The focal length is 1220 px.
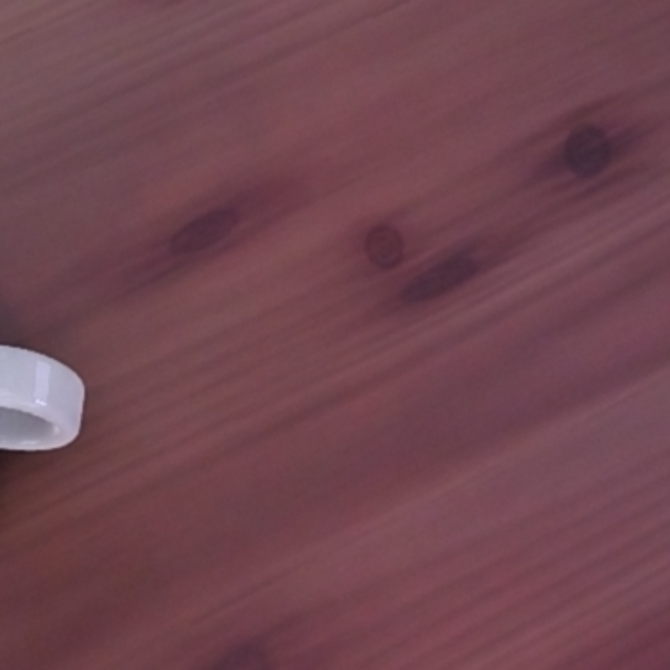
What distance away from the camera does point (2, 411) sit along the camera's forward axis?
11.68 inches

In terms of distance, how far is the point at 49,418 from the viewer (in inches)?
10.59

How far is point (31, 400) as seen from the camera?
0.863 feet

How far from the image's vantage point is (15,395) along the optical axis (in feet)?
0.858
